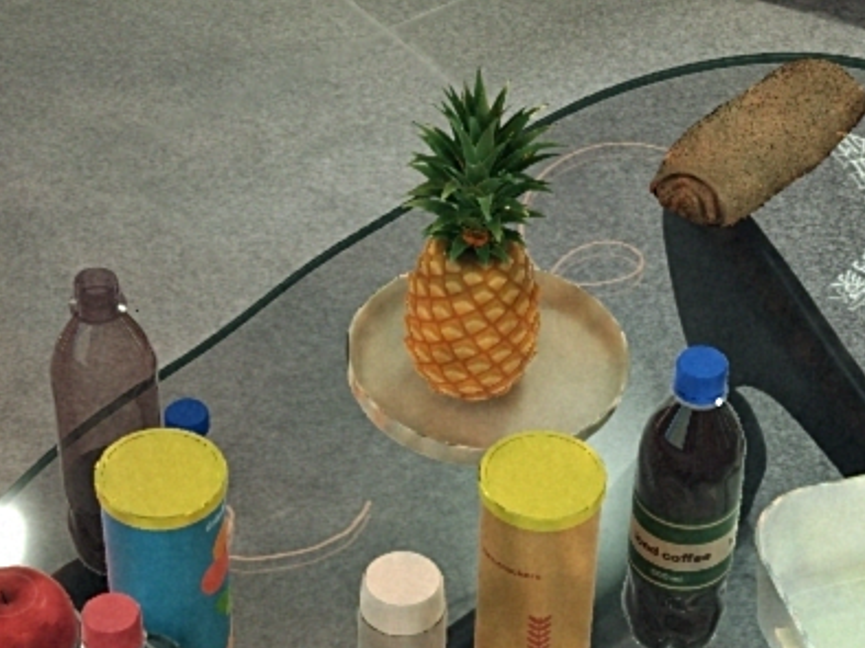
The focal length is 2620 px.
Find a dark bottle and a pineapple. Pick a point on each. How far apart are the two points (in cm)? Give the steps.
Dark bottle: pixel (675, 587), depth ≈ 156.6 cm
Pineapple: pixel (475, 269), depth ≈ 169.1 cm
Offset across the image ≈ 23.7 cm
Depth offset = 169.1 - 156.6 = 12.5 cm
Straight-line distance = √(offset across the image² + depth offset²) = √(23.7² + 12.5²) = 26.8 cm
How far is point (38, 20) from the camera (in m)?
2.702
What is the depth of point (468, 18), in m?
2.751
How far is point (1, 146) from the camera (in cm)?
255.4
